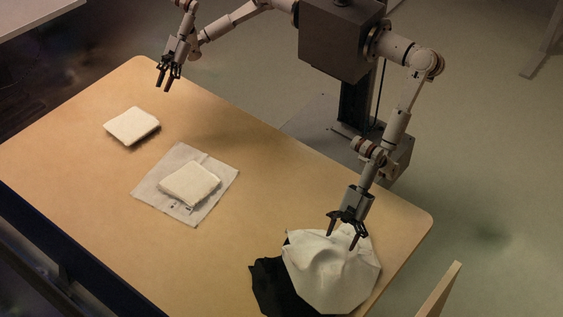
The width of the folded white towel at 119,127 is 16 cm.
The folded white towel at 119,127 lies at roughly 227 cm from the camera.
